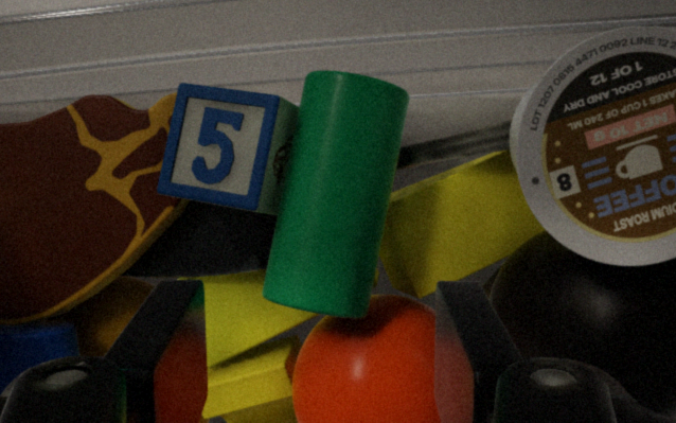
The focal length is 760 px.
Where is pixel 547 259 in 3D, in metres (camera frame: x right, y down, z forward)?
(0.053, 0.012, 0.191)

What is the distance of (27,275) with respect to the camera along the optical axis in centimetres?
22.7

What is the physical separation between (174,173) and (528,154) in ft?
0.299

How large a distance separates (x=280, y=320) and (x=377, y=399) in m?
0.047

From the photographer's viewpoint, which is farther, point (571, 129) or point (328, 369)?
point (328, 369)

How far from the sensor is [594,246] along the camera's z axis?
163 mm

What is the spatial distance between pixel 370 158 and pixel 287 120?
0.025 meters

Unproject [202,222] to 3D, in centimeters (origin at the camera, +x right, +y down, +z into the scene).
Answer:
(-4.0, 0.3, 22.7)

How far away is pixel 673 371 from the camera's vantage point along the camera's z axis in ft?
0.565

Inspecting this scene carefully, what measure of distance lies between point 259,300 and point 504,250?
2.90 inches

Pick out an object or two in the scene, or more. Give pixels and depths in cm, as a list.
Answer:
- green block [323, 204]: 18.8 cm

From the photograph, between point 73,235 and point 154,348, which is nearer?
point 154,348

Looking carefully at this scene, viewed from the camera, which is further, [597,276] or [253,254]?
[253,254]

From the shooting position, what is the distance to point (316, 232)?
0.187 m

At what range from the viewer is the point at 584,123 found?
0.523 ft

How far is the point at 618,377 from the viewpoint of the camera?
6.80 inches

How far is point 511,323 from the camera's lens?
0.641ft

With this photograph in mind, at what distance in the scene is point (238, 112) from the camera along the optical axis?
0.193 m
